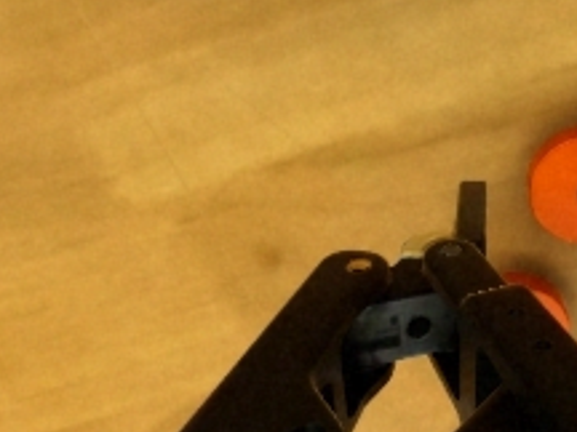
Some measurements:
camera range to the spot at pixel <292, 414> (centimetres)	8.6
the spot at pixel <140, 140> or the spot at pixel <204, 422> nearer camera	spot at pixel <204, 422>
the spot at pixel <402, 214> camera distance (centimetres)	19.5
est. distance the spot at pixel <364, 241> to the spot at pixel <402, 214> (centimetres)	1.7
